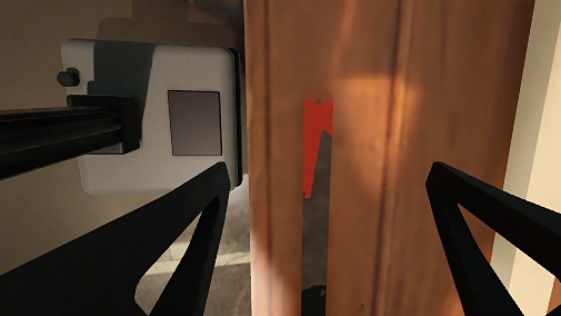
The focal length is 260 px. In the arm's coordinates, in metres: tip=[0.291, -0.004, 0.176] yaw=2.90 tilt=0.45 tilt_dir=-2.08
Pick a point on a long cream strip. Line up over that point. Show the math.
Long cream strip: at (549, 92)
Where the gripper would land: (306, 141)
Error right in the picture ≈ 0.153 m
Error up in the picture ≈ 0.035 m
Picture right, in the arm's axes = (cos(yaw), sin(yaw)) = (cos(2.90), sin(2.90)) = (-0.971, 0.239)
Picture up, in the arm's axes = (-sin(yaw), cos(yaw)) = (-0.239, -0.971)
Move = error right × picture right + error up × picture up = 0.153 × (-0.971, 0.239) + 0.035 × (-0.239, -0.971) = (-0.157, 0.003) m
Target = tip + move = (0.291, -0.004) + (-0.157, 0.003) = (0.134, -0.001) m
Length of the move = √((-0.157)² + 0.003²) = 0.157 m
Already lined up (within 0.02 m)? 0.157 ≥ 0.02, so no
